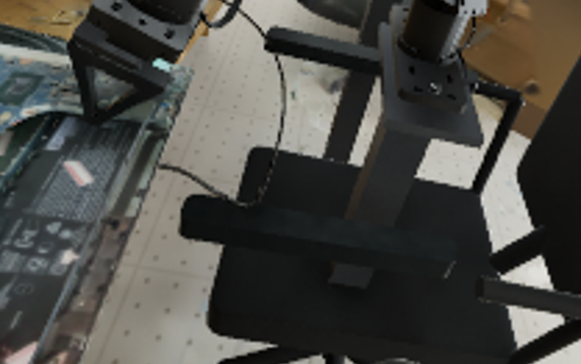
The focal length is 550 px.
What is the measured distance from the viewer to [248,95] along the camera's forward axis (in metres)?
1.823

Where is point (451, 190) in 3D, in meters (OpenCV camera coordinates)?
(0.317, 0.011, 1.044)

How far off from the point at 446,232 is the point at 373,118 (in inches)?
37.58

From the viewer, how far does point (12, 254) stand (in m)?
0.363

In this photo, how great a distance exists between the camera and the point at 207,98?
1.772m

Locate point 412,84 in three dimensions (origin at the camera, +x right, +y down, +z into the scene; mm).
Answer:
(121, -97, 515)

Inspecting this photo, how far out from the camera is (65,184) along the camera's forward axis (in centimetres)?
40.8

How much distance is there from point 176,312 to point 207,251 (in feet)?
0.556

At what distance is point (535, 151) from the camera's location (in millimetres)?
939

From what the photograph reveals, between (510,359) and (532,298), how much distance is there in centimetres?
23.4

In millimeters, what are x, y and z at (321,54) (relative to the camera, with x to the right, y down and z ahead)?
(55, -223, 914)

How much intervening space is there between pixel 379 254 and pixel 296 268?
26.2 centimetres

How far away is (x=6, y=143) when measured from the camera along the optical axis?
0.428 m

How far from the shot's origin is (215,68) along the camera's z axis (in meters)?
1.904

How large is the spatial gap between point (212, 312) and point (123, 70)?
1.596ft

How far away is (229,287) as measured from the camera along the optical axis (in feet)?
2.665

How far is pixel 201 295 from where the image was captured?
1.268m
